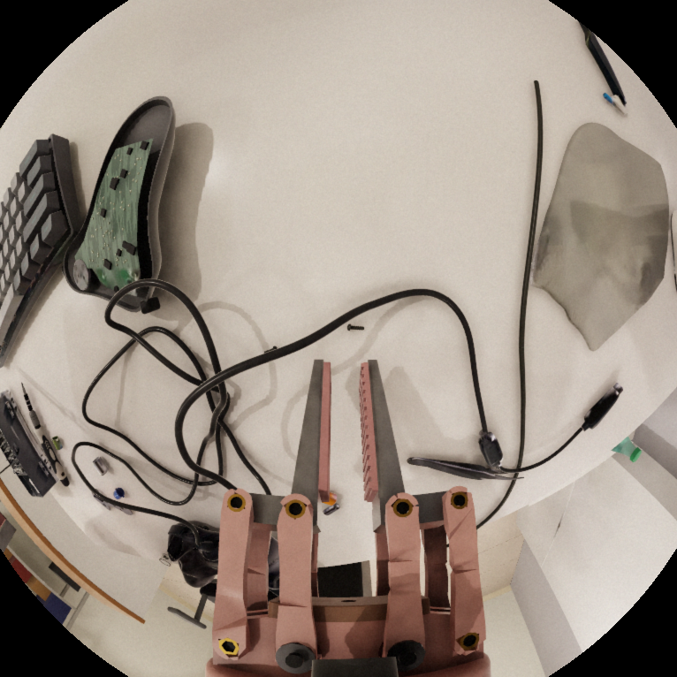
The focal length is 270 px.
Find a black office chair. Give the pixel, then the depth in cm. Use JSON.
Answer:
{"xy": [205, 592], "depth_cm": 73.9}

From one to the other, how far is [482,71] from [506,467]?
30.0cm

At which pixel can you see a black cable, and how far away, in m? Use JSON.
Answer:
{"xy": [494, 460], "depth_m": 0.165}

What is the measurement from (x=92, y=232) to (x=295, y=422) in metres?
0.179

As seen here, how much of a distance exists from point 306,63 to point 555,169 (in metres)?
0.176

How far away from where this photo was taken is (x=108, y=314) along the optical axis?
0.107m

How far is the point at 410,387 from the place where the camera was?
0.527ft

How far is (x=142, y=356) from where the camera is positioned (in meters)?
0.158

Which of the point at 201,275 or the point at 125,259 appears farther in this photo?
the point at 201,275

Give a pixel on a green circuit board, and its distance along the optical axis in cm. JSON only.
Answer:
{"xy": [138, 184], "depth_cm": 10.1}

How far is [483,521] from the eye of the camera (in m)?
0.198

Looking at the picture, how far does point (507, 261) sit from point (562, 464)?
211 millimetres

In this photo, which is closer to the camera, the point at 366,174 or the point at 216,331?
the point at 366,174

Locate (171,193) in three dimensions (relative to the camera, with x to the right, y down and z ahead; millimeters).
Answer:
(-102, -89, 129)

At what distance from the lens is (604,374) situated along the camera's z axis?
0.522 ft

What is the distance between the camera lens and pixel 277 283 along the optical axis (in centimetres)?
14.5

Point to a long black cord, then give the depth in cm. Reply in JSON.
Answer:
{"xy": [522, 320], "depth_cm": 14.4}

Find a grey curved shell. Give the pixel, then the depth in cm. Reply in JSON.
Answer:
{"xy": [599, 246], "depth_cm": 12.8}

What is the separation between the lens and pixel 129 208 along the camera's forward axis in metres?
0.104

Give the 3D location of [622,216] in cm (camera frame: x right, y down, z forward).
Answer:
(22.9, -9.8, 11.9)

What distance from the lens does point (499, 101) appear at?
109mm
